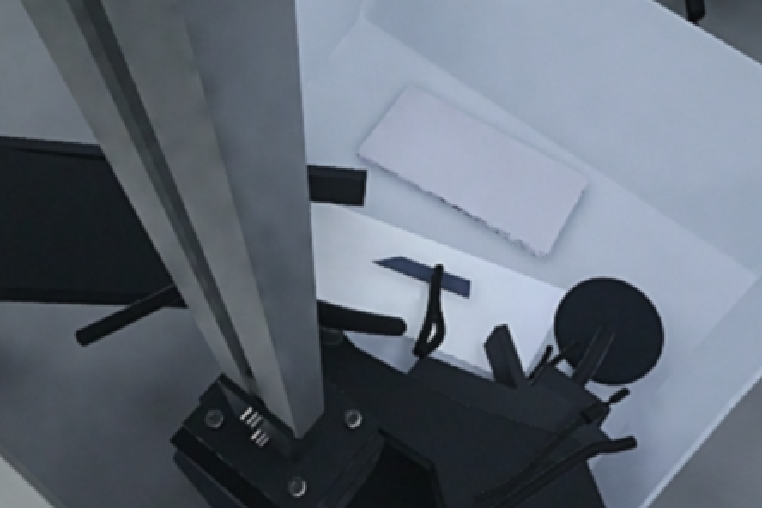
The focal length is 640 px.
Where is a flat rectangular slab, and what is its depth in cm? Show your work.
Pixel: (476, 150)
Endpoints: (384, 118), (566, 219)
Apparent span = √((566 − 384)² + (219 − 118)²) = 208 px
Physical span ≈ 14.7 cm
Distance = focal length × physical span / apparent span = 640 × 14.7 / 208 = 45.2 cm
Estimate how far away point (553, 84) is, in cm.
46.9
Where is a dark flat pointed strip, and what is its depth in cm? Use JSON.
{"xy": [390, 263], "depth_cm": 41.1}
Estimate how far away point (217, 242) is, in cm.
11.9
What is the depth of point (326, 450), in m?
0.306
